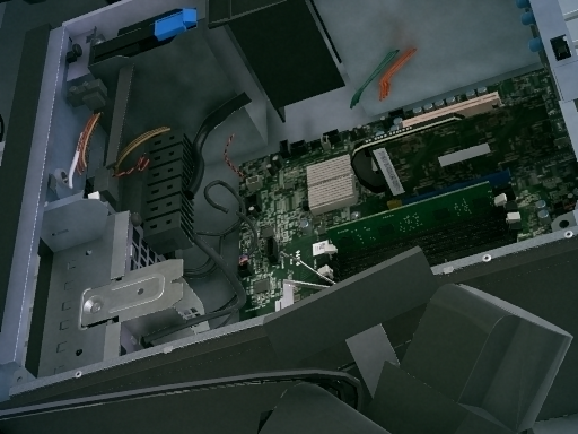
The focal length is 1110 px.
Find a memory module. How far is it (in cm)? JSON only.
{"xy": [438, 214], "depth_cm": 86.7}
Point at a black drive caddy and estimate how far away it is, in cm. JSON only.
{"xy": [141, 41], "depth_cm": 95.6}
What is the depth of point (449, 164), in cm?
87.6
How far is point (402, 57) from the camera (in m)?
0.955
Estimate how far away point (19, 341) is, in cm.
76.8
